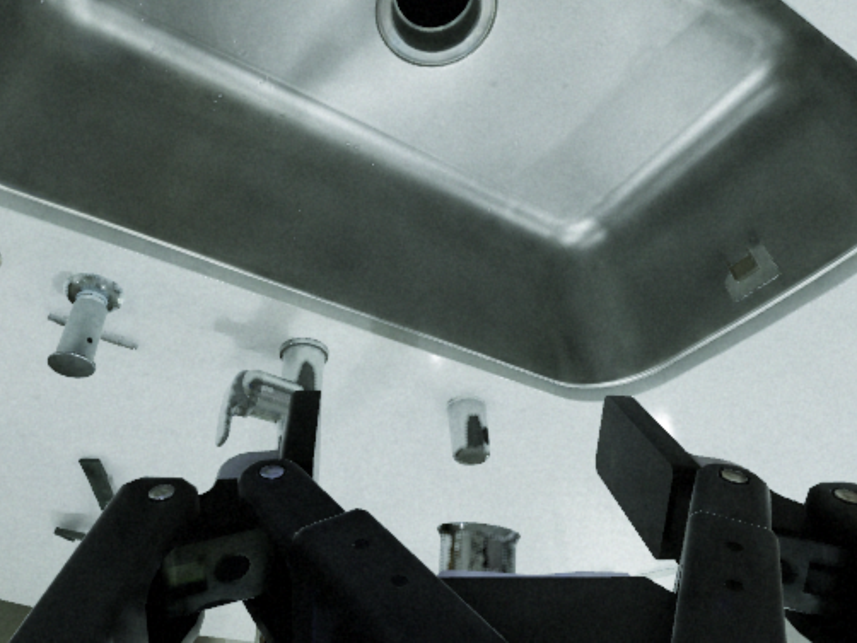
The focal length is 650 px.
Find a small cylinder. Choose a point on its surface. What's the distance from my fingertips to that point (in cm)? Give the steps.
Where the fingertips would meet: at (455, 414), depth ≈ 17.1 cm
Small cylinder: at (473, 447), depth ≈ 69.1 cm
Forward = object depth - fingertip depth = 69.1 - 17.1 = 52.0 cm
Right of the fingertips ≈ 8.5 cm
Down from the fingertips ≈ 12.6 cm
Total distance = sqrt(forward^2 + right^2 + down^2) = sqrt(52.0^2 + 8.5^2 + 12.6^2) = 54.2 cm
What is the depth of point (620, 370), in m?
0.748
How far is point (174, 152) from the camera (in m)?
0.622
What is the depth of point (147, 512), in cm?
10.3
